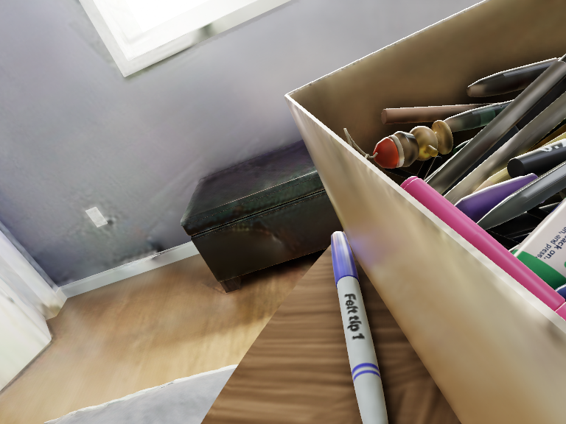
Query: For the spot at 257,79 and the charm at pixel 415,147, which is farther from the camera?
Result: spot at 257,79
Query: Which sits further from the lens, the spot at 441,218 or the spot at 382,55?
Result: spot at 382,55
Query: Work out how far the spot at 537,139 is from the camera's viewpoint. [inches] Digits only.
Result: 7.3
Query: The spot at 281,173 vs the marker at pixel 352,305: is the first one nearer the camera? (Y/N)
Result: N
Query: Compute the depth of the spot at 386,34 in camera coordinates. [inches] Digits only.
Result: 72.0
